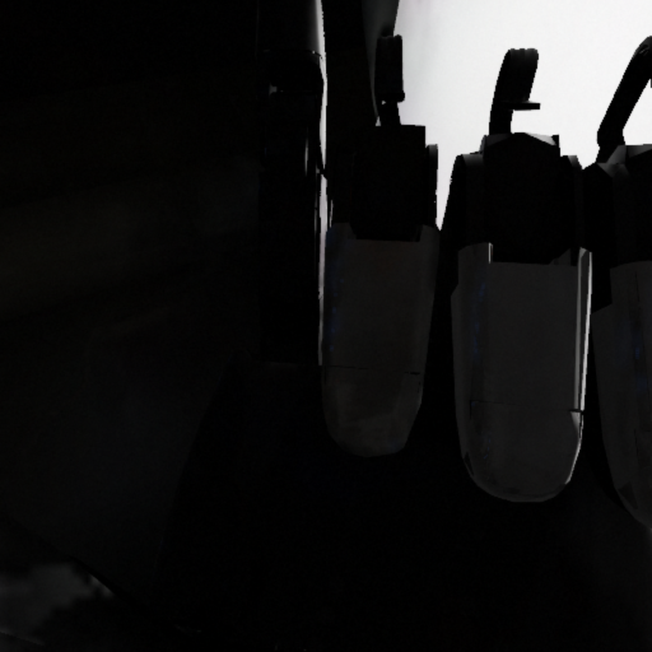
Note to self: check how much farther pixel (264,292) is from the camera than pixel (476,527).

~3.8 cm.

What's the distance to pixel (315,396) from the camera position?

~9.1 cm.

Pixel (278,385) is how far from the camera?

~9.4 cm.

Quick one: depth of pixel (453,627)?

~6.4 cm.

Camera distance of pixel (294,82)?

~10.1 cm.

What's the range from the camera to pixel (220,437)?

~8.7 cm.

how far pixel (264,292) from pixel (453,627)

~8.0 cm.

